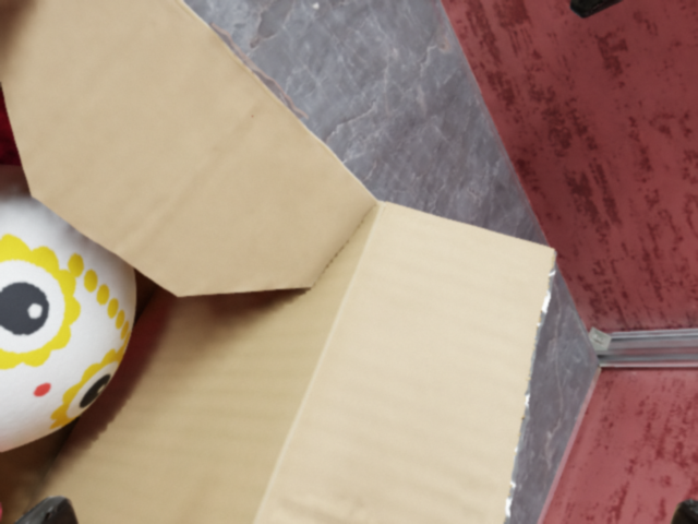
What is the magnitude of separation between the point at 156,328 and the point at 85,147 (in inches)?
5.33

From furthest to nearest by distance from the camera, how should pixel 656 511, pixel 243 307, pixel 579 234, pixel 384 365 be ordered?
pixel 579 234
pixel 656 511
pixel 243 307
pixel 384 365

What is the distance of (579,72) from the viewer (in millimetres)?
595

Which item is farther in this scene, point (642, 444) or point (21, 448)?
point (642, 444)

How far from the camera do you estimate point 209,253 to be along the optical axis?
0.193 meters

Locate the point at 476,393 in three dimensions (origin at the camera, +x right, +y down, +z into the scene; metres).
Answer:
(0.038, 0.039, 0.181)

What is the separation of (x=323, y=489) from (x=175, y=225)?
0.292ft

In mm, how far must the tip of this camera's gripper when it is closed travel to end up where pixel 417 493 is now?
73

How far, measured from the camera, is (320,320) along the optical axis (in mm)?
199

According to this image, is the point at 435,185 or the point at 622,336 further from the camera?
the point at 622,336

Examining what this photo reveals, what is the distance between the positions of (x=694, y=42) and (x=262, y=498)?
0.548 meters

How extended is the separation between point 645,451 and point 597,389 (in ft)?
0.393

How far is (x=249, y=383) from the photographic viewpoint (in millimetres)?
205

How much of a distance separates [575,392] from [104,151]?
0.600 m

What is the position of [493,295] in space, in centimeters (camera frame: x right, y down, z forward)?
(4.7, 1.1, 19.9)

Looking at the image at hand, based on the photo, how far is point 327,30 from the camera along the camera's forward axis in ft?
1.480

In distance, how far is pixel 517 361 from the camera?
186 millimetres

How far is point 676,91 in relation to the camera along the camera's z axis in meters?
0.557

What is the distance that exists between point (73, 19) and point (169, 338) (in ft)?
0.484

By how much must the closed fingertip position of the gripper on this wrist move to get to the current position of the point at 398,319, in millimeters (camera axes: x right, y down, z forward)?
(12, -25, 96)

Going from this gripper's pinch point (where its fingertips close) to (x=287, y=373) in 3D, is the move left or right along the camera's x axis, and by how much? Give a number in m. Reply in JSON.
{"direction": "left", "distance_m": 0.023}

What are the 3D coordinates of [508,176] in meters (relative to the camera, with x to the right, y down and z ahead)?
(0.161, -0.087, 0.614)

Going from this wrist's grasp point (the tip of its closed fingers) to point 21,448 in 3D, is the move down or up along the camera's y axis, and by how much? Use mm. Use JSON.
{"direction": "down", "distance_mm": 38}

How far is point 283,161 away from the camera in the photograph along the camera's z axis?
19.8 centimetres

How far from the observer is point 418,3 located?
541 mm

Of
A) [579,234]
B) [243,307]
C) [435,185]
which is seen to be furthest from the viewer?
[579,234]

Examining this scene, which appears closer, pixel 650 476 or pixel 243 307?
pixel 243 307
